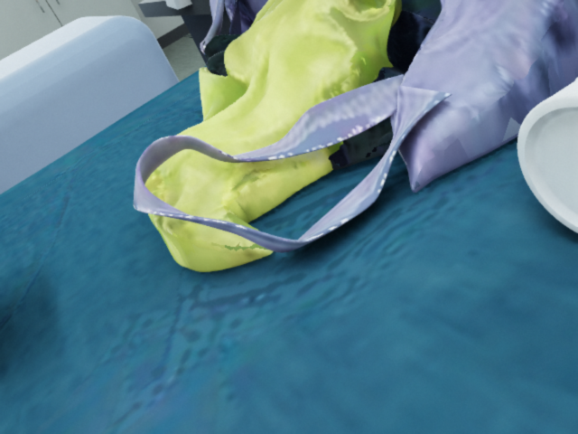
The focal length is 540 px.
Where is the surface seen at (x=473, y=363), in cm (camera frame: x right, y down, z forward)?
(3.4, 2.7, 10.0)

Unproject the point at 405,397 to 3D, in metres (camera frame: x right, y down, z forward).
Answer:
(0.022, 0.033, 0.100)

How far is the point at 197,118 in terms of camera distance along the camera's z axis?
0.888 ft

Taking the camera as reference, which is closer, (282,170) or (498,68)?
(498,68)

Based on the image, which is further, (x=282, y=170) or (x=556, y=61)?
(x=282, y=170)

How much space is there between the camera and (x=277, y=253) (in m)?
0.152

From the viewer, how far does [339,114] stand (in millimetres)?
164

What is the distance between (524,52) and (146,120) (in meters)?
0.212

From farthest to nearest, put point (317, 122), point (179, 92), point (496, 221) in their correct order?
point (179, 92) → point (317, 122) → point (496, 221)

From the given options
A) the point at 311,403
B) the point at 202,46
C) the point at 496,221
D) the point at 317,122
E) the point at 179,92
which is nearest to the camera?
the point at 311,403

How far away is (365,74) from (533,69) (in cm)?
5.5

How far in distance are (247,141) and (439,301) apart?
93mm

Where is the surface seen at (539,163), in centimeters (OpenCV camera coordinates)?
(5.1, -1.1, 11.0)

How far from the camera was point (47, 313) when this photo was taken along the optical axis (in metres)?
0.177

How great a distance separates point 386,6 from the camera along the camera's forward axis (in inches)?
7.38

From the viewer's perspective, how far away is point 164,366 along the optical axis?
5.26 inches

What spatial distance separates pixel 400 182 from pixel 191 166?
7.0 cm

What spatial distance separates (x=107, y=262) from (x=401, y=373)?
12.0 centimetres

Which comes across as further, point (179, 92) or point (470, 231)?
point (179, 92)

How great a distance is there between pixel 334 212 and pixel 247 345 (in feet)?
0.143

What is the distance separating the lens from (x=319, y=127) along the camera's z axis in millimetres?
165

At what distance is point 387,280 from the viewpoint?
126 mm

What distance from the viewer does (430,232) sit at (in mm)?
134
